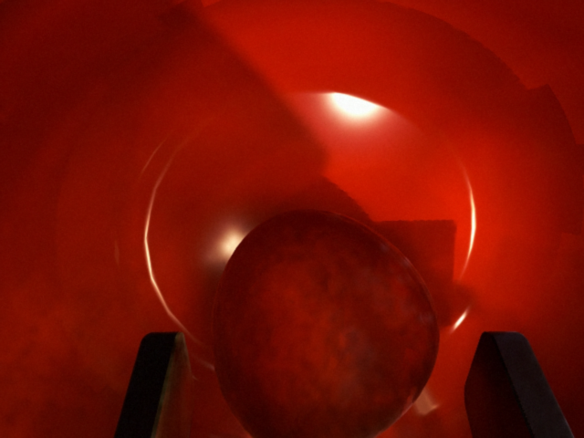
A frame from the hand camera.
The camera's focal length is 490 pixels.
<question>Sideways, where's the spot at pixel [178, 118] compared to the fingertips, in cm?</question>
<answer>left 3.0</answer>
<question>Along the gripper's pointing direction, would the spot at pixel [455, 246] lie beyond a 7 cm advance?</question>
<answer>no</answer>
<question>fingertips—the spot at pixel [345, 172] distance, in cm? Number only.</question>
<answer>3.8</answer>
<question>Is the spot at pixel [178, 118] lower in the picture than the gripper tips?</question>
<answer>no</answer>
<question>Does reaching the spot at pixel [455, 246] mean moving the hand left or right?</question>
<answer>right</answer>
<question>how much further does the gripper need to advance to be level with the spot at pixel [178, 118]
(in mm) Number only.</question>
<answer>29</answer>
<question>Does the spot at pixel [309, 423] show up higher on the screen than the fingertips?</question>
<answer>no</answer>
